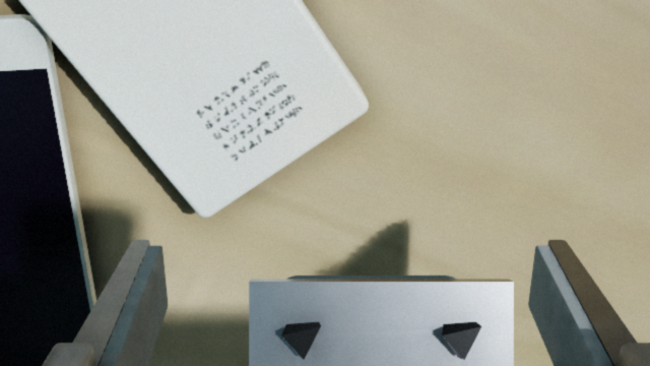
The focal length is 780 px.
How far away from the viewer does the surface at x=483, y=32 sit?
~23.2 cm.
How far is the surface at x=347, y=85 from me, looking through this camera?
~21.8 cm.
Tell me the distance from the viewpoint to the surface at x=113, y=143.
~23.4 cm.
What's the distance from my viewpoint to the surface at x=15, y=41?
~21.0 cm.
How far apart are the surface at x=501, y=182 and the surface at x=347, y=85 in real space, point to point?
~6.7 cm.
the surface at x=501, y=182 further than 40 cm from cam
Nope.
